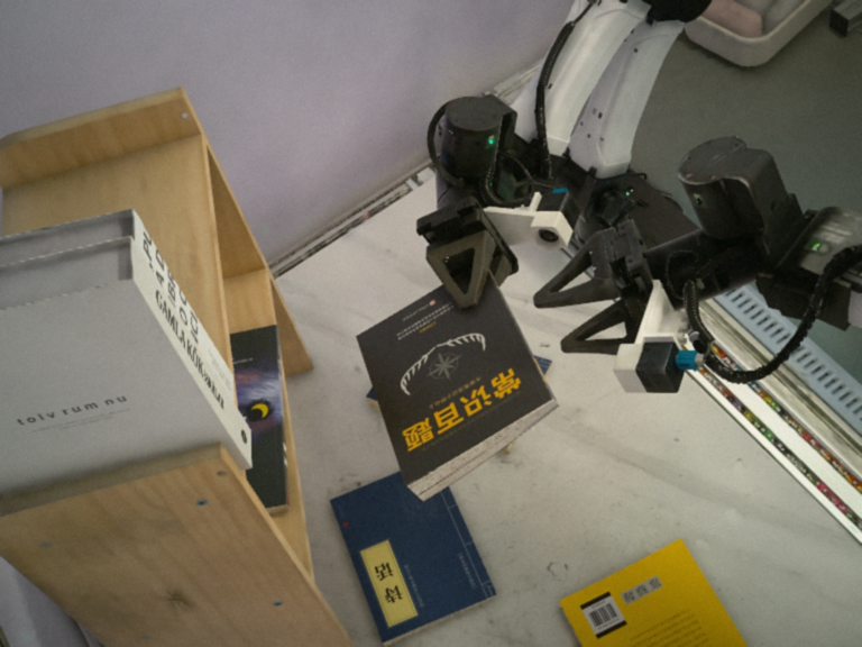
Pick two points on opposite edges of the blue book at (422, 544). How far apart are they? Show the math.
Actual size: about 13.0 cm
Opposite edges: (357, 573), (466, 526)
Size in the image = sqrt((466 - 357)^2 + (573 - 526)^2) = 119 px
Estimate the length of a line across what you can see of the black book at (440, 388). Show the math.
Actual size: about 14.8 cm
Opposite edges: (382, 418), (528, 344)
Size in the image = sqrt((528 - 382)^2 + (418 - 344)^2) = 164 px
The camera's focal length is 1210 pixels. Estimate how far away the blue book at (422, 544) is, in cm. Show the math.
Distance = focal length * actual size / size in the image = 1210 * 13.0 / 119 = 132.2 cm
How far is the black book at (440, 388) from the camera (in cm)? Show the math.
Distance = focal length * actual size / size in the image = 1210 * 14.8 / 164 = 109.2 cm
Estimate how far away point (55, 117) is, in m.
1.30
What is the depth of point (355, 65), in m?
1.50
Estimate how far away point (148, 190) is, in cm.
111.8
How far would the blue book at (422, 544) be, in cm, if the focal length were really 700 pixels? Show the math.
Distance = focal length * actual size / size in the image = 700 * 13.0 / 119 = 76.5 cm
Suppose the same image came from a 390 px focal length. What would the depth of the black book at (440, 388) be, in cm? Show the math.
Distance = focal length * actual size / size in the image = 390 * 14.8 / 164 = 35.2 cm
